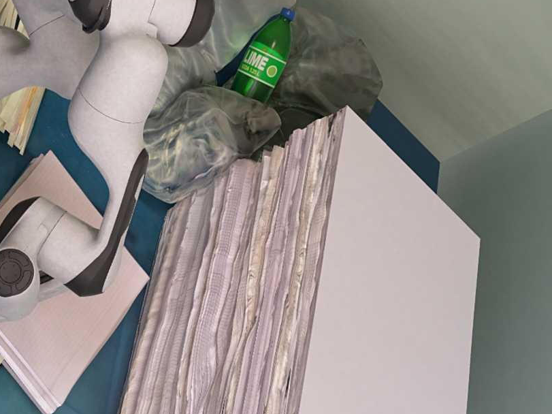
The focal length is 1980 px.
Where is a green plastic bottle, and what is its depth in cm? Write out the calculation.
Pixel: (271, 37)
Endpoints: (248, 48), (284, 66)
Apparent span = sqrt((284 - 248)**2 + (66 - 48)**2) = 40 px
True span ~ 8.0 cm
Distance = focal length * true span / apparent span = 1980 * 8.0 / 40 = 396.0 cm
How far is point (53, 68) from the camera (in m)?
3.11
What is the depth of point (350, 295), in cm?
332.9
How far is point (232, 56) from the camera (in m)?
3.85
